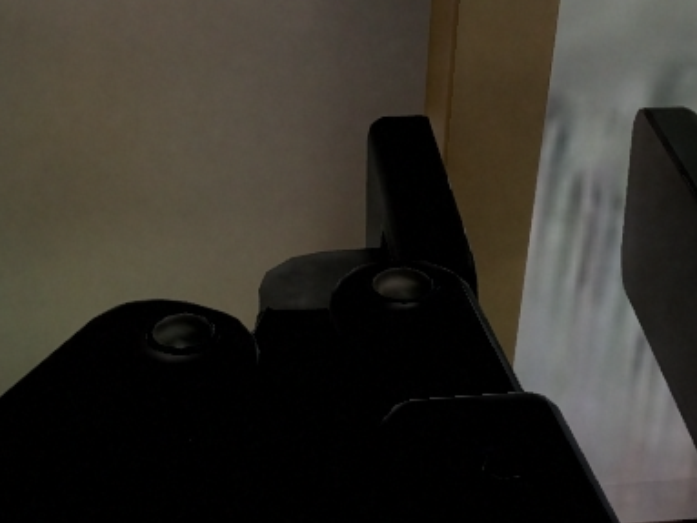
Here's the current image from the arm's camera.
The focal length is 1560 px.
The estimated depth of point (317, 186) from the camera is 195 mm.
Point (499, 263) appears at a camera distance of 183 mm.
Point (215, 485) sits 120 mm from the camera.
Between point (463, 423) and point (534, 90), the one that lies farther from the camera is point (534, 90).
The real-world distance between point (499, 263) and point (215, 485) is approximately 72 mm.
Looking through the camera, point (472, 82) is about 165 mm away.
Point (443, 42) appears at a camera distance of 169 mm.
